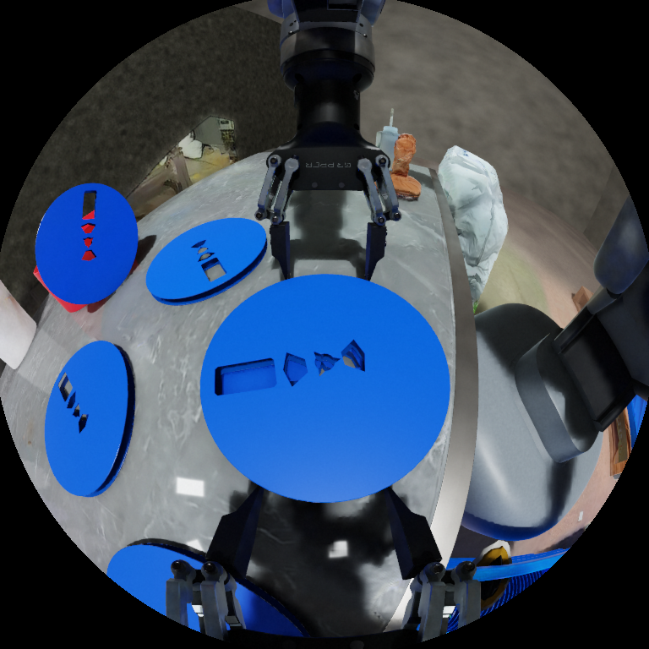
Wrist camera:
Find the distance between pixel (289, 211) and the camera. (Unit: millimeters) Answer: 343
What's farther from the viewpoint: pixel (324, 410) or pixel (519, 466)? Answer: pixel (519, 466)
What's the depth to pixel (113, 460)? (Unit: millimeters) Answer: 106
how far between pixel (113, 460) and pixel (374, 424)
(Unit: millimeters) Answer: 210
What's the distance between pixel (180, 465) and pixel (289, 211)? (Unit: millimeters) Answer: 367
